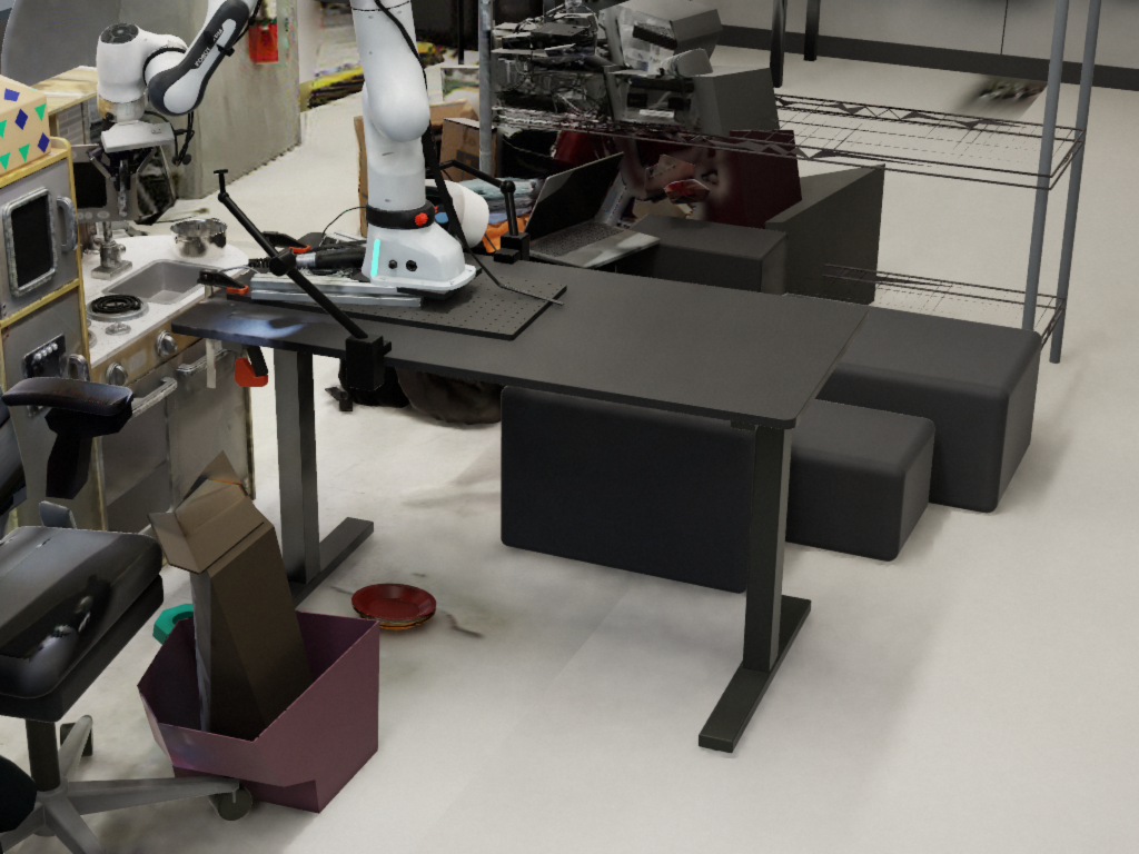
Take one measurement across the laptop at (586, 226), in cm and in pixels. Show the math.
Physical span ~ 24.8 cm
Opposite edges: (565, 171), (602, 265)
Apparent span = sqrt((602 - 565)**2 + (265 - 171)**2) = 101 px
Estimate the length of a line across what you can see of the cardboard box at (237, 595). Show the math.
Physical span ~ 16.8 cm
Opposite edges: (193, 608), (288, 582)
Apparent span = sqrt((288 - 193)**2 + (608 - 582)**2) = 98 px
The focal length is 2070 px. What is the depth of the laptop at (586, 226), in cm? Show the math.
Distance = focal length * physical span / apparent span = 2070 * 24.8 / 101 = 508.3 cm
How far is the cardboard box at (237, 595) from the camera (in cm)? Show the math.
Distance = focal length * physical span / apparent span = 2070 * 16.8 / 98 = 354.9 cm
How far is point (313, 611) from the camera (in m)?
4.36
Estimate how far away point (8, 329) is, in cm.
382.7
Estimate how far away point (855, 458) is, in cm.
454.5
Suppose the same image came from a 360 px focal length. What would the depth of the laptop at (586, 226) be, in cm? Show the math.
Distance = focal length * physical span / apparent span = 360 * 24.8 / 101 = 88.4 cm
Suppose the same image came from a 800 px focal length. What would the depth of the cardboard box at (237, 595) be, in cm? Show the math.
Distance = focal length * physical span / apparent span = 800 * 16.8 / 98 = 137.1 cm
